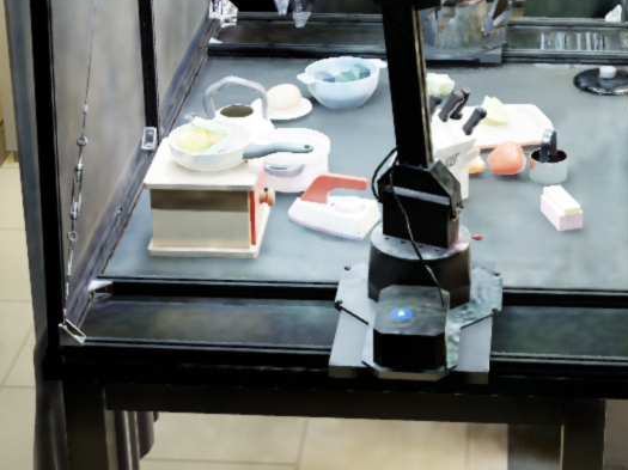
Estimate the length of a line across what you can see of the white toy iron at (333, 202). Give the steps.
Actual size ≈ 11.1 cm
Opposite edges: (302, 195), (380, 214)
Apparent size = √((380 − 302)² + (214 − 195)²) = 80 px
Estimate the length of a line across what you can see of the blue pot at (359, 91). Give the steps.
Actual size ≈ 12.2 cm
Opposite edges: (303, 83), (377, 83)
Apparent size = 377 − 303 = 74 px
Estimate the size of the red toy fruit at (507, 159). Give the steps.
Actual size ≈ 5.5 cm
Opposite edges: (494, 173), (520, 147)
Apparent size = √((520 − 494)² + (173 − 147)²) = 37 px
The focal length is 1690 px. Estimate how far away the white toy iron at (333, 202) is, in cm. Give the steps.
Distance = focal length × actual size / apparent size = 1690 × 11.1 / 80 = 234.5 cm
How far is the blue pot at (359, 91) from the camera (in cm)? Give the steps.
Distance = focal length × actual size / apparent size = 1690 × 12.2 / 74 = 278.6 cm
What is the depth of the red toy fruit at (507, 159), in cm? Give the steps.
Distance = focal length × actual size / apparent size = 1690 × 5.5 / 37 = 251.2 cm
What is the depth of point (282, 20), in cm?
311.8
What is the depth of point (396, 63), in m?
1.958
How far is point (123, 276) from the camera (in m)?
2.176
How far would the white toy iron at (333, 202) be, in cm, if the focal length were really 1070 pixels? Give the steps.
Distance = focal length × actual size / apparent size = 1070 × 11.1 / 80 = 148.5 cm
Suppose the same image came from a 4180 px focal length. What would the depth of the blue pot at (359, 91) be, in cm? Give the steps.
Distance = focal length × actual size / apparent size = 4180 × 12.2 / 74 = 689.1 cm
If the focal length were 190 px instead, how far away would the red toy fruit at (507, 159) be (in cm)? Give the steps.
Distance = focal length × actual size / apparent size = 190 × 5.5 / 37 = 28.2 cm
